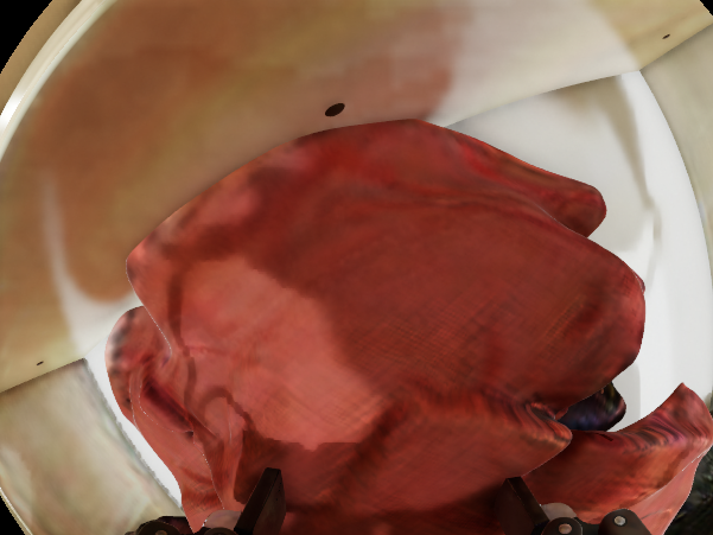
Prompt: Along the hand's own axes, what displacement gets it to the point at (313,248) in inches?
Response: Left 1.2 inches, then up 3.8 inches, then forward 0.2 inches.

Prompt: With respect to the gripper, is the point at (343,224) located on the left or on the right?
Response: Left.

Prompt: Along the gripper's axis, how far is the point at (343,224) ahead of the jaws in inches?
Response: 0.3 inches.

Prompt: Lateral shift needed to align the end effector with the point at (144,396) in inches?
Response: Left 5.1 inches.

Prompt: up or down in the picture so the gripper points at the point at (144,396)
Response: Up.

